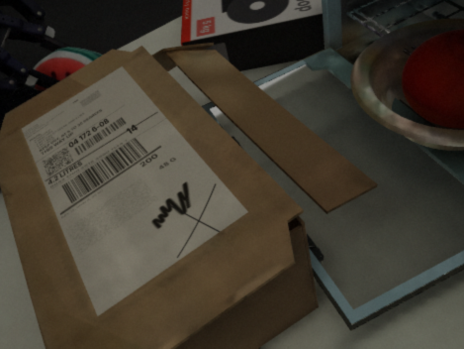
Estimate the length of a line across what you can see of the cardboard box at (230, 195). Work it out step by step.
Real size ≈ 25.2 cm
Endpoints: (2, 195), (360, 195)
Apparent size = 360 − 2 = 358 px
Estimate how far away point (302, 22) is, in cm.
52.0
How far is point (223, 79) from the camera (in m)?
0.410
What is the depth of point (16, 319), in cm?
40.8
